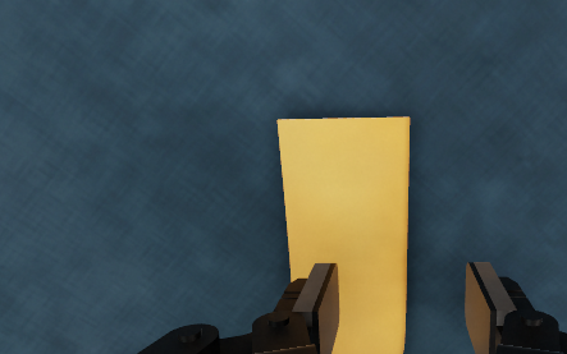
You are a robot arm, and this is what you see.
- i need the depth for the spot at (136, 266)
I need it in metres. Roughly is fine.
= 0.20
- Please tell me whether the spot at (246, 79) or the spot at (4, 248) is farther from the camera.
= spot at (4, 248)
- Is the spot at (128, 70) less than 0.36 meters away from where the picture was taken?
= Yes.
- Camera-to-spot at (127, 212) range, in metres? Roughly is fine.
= 0.19
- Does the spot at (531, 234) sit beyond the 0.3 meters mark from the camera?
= No.
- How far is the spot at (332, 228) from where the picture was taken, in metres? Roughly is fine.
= 0.18
